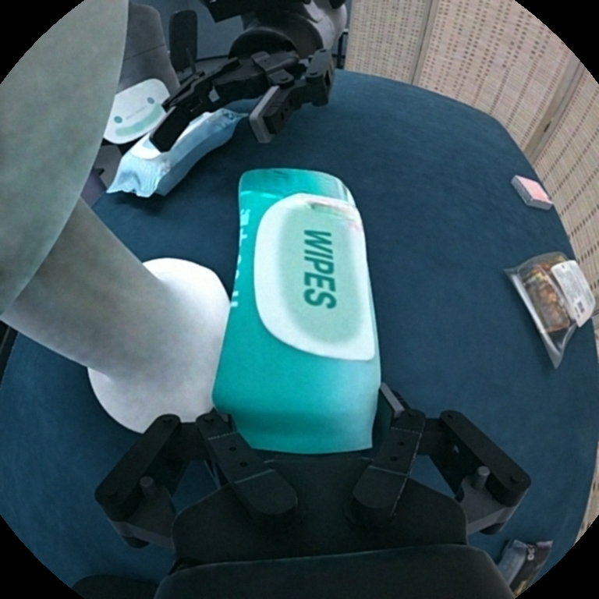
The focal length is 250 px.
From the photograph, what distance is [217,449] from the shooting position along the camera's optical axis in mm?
71

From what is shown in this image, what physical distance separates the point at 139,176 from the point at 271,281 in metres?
0.221

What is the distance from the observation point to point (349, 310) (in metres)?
0.130

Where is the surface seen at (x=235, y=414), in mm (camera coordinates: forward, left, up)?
(105, 29, -52)

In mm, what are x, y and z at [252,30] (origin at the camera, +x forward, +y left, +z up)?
(124, 40, 226)

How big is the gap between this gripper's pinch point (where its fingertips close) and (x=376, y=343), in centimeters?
5.1

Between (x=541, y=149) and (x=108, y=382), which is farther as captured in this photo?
(x=541, y=149)

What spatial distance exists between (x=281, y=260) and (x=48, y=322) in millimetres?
116

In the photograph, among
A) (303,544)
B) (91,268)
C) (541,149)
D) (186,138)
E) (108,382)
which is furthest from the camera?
(541,149)

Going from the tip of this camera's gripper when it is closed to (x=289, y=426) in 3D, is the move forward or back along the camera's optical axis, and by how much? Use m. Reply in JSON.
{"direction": "back", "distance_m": 0.037}

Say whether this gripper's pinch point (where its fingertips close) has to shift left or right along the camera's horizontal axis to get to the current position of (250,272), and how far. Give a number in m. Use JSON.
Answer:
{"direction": "left", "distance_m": 0.031}

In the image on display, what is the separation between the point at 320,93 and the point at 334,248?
10.5 cm

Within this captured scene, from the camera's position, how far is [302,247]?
139mm

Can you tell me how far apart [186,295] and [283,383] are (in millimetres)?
99

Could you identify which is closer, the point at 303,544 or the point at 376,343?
the point at 303,544

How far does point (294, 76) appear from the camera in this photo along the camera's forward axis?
146 mm

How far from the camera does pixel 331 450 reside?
114mm

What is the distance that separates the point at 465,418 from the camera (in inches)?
3.46

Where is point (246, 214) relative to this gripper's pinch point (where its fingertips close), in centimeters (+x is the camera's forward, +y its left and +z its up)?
(0.0, 3.8, 11.1)

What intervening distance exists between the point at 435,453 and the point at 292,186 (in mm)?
179

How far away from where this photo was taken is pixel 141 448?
69mm

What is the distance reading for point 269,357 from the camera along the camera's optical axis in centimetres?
11.1

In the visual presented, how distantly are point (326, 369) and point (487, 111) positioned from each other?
903 mm

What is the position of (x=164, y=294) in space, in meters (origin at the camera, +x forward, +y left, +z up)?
(0.138, 0.081, 0.003)

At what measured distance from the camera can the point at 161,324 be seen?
127 mm

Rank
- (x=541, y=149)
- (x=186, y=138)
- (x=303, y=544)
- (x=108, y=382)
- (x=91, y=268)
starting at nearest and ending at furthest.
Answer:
(x=303, y=544) < (x=91, y=268) < (x=108, y=382) < (x=186, y=138) < (x=541, y=149)
